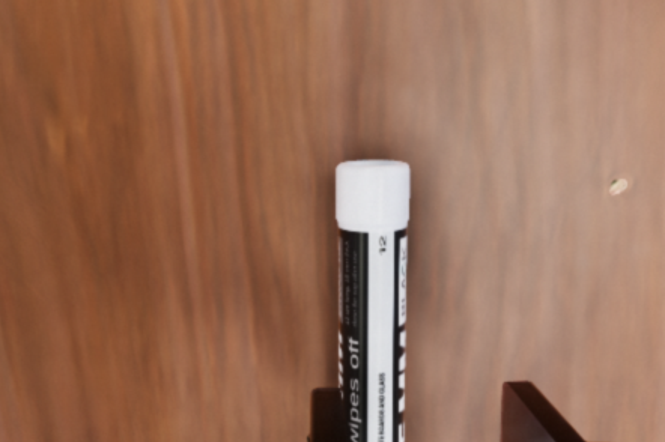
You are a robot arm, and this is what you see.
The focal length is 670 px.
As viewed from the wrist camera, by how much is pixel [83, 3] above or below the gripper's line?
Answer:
Up 3.9 inches
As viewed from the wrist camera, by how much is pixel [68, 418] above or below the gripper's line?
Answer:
Down 0.5 inches
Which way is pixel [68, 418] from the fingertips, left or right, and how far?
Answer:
Left 3.7 inches
